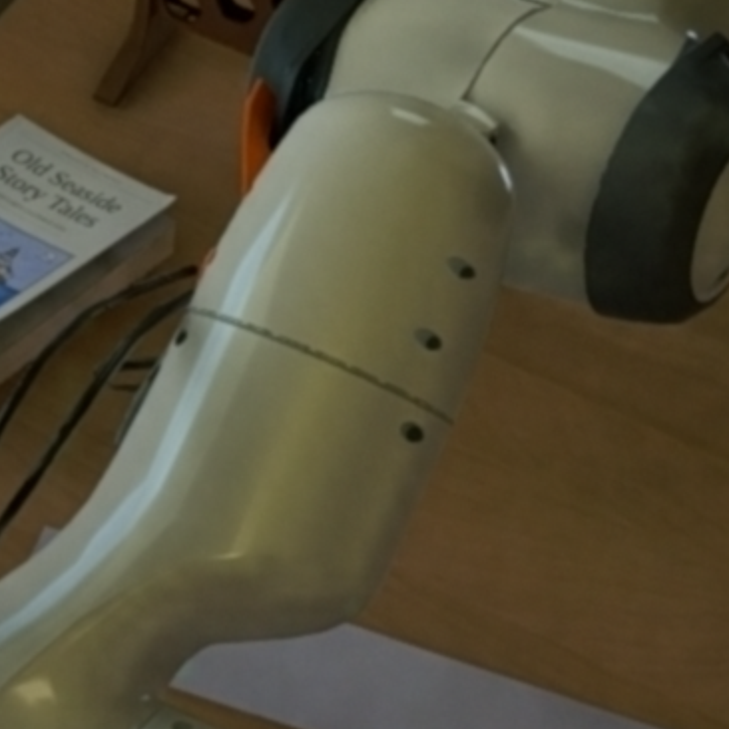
Prompt: Can you tell me whether point <112, 126> or point <104, 632> is closer to the camera?
Response: Point <104, 632>.

Prompt: How far is point <112, 126> away from point <692, 347> in feet?
Response: 1.2 feet.

Prompt: Quick one: depth of point <52, 16> in feet?
Response: 7.1 feet.

Prompt: Estimate the camera's range to point <692, 347>. [feet]
Response: 6.7 feet.

Prompt: What distance is point <590, 600> from the camera at in feet?
Response: 6.3 feet.

Prompt: I'd like the distance from the camera to point <162, 228>. [feet]
Response: 6.5 feet.

Prompt: Depth of point <449, 518> from the viewer in feet?
Response: 6.4 feet.

